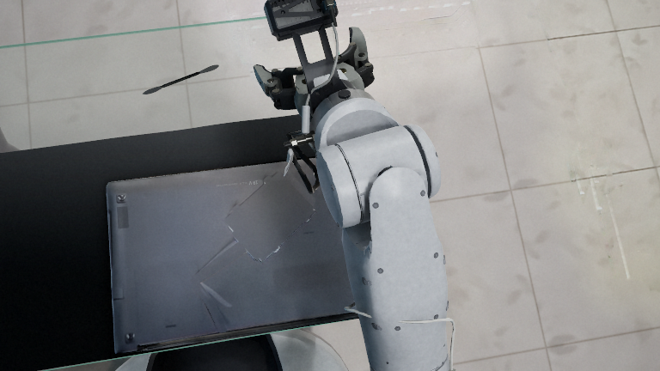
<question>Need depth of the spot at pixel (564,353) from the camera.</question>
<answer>From the look of it, the spot at pixel (564,353) is 1.58 m from the camera.</answer>
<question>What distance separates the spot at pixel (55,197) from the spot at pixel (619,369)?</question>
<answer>The distance separating the spot at pixel (55,197) and the spot at pixel (619,369) is roughly 1.51 m.</answer>
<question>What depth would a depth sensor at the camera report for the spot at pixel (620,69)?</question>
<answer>The range from the camera to the spot at pixel (620,69) is 1.77 m.</answer>
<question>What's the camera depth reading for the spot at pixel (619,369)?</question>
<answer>The spot at pixel (619,369) sits 1.58 m from the camera.</answer>
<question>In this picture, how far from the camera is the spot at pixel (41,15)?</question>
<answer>The scene depth at the spot at pixel (41,15) is 1.67 m.</answer>
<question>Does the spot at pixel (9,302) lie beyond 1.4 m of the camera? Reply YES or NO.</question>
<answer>NO</answer>
